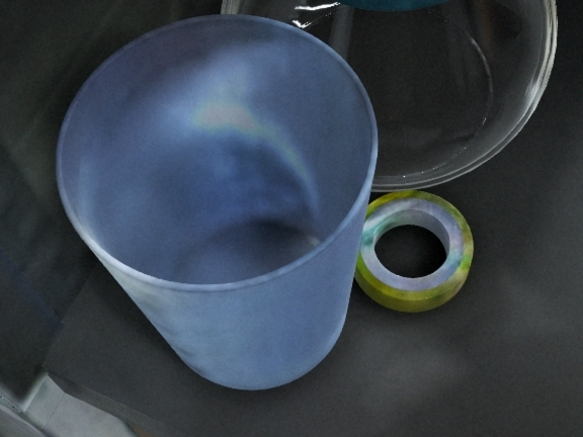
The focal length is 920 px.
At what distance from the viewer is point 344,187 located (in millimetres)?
303

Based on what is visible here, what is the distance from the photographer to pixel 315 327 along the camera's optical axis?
0.291 meters

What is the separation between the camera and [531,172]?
37.6 centimetres

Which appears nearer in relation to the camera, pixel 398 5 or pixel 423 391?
pixel 398 5

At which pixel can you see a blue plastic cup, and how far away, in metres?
(274, 160), 0.328 metres

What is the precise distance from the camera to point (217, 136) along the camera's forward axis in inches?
12.47

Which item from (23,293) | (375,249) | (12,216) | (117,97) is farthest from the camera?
(375,249)

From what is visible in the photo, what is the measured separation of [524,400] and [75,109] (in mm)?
190

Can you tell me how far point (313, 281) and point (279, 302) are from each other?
0.011 m

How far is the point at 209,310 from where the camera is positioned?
0.802 feet

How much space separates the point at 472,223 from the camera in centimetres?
36.7

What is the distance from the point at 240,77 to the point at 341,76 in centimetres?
4.2

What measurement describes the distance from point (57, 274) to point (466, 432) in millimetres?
160

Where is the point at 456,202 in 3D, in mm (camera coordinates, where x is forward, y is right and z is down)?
(372, 67, -6)

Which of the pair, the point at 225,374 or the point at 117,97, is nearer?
the point at 117,97

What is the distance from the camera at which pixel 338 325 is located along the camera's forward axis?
323mm

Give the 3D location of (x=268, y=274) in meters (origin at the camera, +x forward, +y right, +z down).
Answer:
(0.231, -0.006, 0.014)

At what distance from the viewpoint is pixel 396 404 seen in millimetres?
336
